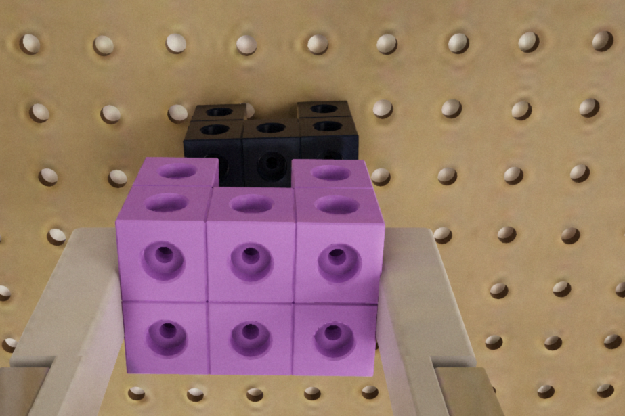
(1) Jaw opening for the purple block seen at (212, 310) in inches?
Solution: 2.3 inches
